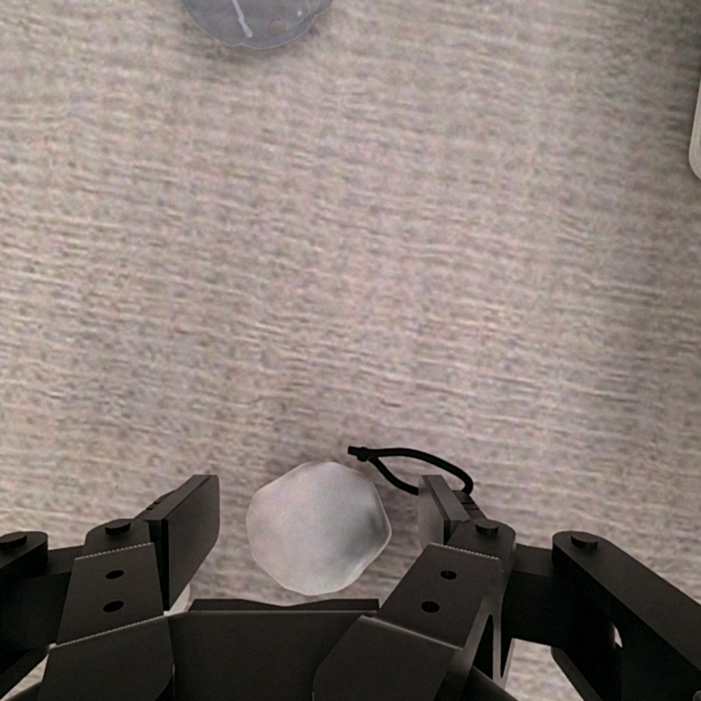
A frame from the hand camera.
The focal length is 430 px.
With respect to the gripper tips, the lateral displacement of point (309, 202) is 5 millimeters to the left.
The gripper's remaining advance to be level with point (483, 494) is 26 millimeters.
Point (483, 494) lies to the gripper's right.
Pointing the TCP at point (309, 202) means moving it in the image up.
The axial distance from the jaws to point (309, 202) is 26 millimeters.
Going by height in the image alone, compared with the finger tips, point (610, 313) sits higher.
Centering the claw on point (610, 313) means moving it 108 millimeters to the right and 63 millimeters up.
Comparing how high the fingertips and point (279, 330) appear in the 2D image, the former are lower.
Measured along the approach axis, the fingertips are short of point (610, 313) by 25 millimeters.
